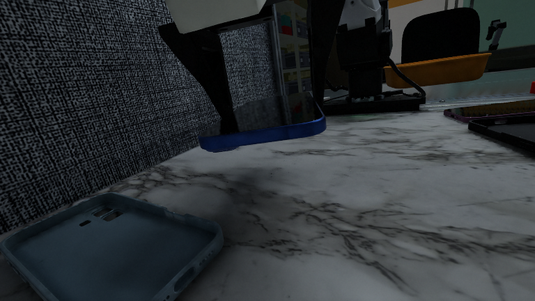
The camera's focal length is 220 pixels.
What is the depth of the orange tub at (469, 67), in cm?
62.5
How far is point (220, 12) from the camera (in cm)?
7.2
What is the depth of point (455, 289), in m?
0.092
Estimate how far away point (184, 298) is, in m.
0.106
